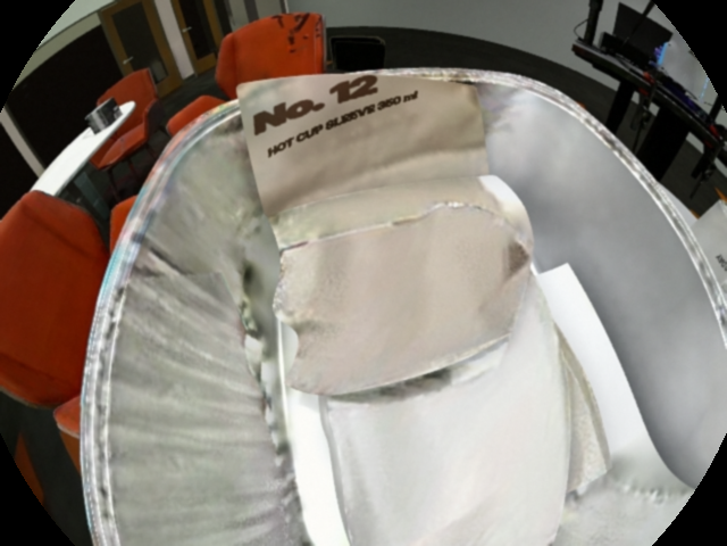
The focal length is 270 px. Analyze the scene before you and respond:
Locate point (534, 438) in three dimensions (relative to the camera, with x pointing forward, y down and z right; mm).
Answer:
(85, 70, 72)

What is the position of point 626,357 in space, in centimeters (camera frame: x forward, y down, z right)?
(9.9, 4.8, 15.0)

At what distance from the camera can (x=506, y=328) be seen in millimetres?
112

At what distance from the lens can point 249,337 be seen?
0.451 feet

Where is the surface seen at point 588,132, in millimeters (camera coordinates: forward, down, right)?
(111, -85, 137)

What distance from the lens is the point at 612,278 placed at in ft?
0.365

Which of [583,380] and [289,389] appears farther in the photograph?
[289,389]

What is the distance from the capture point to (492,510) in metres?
0.076

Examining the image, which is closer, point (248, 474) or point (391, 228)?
point (248, 474)

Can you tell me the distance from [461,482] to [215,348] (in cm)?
12.4

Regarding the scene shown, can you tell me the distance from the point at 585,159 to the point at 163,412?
0.242 metres

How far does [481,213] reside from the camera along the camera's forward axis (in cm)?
14.4

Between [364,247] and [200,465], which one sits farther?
[364,247]

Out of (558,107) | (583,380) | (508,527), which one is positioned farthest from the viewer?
(558,107)

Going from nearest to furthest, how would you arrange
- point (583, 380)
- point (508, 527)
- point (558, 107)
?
point (508, 527) < point (583, 380) < point (558, 107)

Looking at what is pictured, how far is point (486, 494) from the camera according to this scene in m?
0.081

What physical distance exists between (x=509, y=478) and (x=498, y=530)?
27mm

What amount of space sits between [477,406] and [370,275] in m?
0.079

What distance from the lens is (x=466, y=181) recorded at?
16.1 cm

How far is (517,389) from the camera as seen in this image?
0.330 feet

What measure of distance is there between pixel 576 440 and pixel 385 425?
89 millimetres

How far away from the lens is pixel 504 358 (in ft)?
0.361

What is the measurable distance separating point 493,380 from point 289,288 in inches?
4.09
